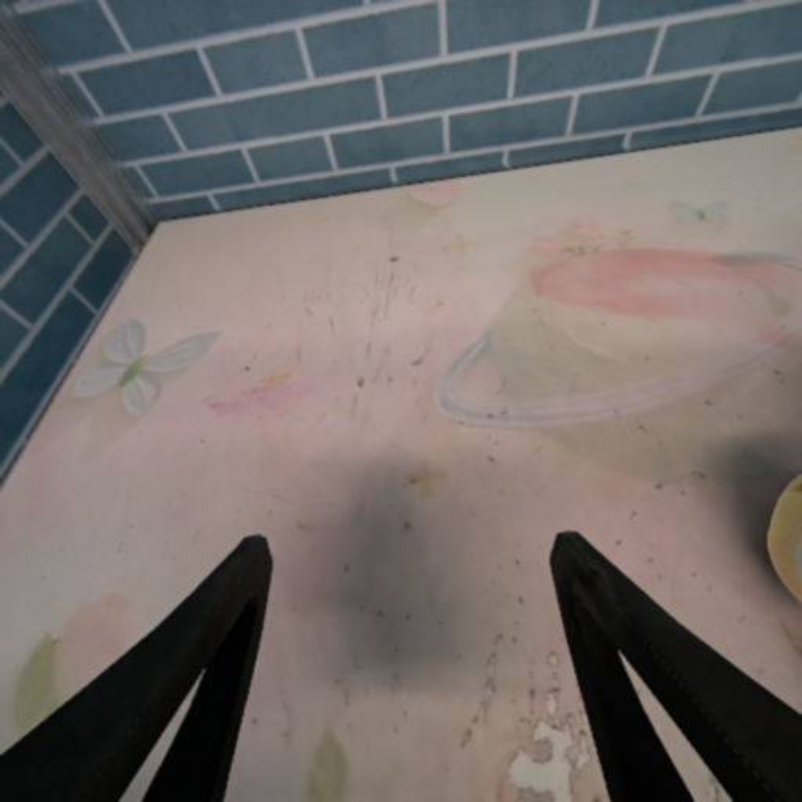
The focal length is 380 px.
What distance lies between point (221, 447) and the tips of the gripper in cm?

19.1 cm.

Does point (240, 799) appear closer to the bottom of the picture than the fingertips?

Yes.

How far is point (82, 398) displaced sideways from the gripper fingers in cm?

Left: 24.7 cm.

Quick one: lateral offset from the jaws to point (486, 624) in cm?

Right: 3.6 cm.

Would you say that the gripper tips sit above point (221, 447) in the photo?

No.

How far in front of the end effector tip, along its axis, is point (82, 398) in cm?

18.3 cm.

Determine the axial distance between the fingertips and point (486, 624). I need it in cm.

2.7 cm.

